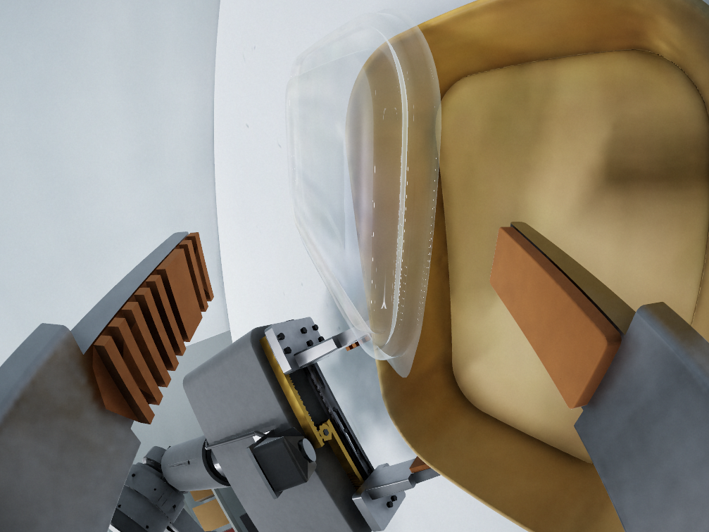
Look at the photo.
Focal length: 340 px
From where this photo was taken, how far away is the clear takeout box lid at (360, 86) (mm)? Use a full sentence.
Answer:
The range from the camera to the clear takeout box lid at (360, 86) is 80 millimeters.
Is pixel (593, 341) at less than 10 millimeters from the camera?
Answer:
no
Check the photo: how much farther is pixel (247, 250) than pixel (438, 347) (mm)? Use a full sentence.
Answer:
The additional distance from the camera to pixel (247, 250), beyond pixel (438, 347), is 268 millimeters.
